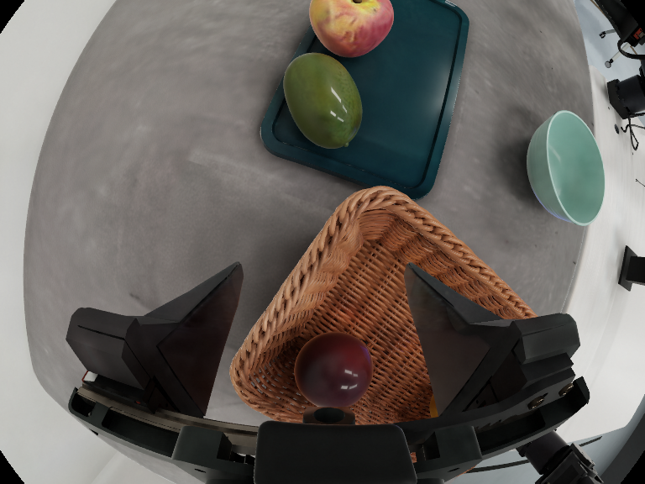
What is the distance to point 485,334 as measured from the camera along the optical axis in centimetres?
6.7

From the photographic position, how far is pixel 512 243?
0.763ft

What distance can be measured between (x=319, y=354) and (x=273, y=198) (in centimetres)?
13.4

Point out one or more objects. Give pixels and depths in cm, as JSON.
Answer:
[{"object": "green fruit", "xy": [311, 100], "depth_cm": 16.7}, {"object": "dark purple fruit", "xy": [347, 375], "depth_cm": 16.5}, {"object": "teal bowl", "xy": [581, 183], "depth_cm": 20.1}]

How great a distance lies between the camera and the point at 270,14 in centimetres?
21.1

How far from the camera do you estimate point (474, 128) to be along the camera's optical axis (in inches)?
8.79

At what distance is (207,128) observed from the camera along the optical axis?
0.724 ft

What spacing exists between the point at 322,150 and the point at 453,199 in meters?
0.131

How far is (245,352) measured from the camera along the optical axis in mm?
172

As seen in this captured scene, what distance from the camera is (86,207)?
224 millimetres

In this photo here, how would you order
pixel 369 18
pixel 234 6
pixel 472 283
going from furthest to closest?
1. pixel 234 6
2. pixel 472 283
3. pixel 369 18

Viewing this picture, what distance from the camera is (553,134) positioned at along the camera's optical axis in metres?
0.205

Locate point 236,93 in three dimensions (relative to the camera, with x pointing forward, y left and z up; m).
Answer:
(0.218, 0.083, 0.143)

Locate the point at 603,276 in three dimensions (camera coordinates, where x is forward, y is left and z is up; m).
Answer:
(0.236, -0.429, -0.052)

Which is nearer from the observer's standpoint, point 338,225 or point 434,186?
point 338,225

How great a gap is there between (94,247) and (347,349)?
0.296 metres

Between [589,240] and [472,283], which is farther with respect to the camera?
[589,240]

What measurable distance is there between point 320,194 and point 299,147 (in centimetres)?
4.5
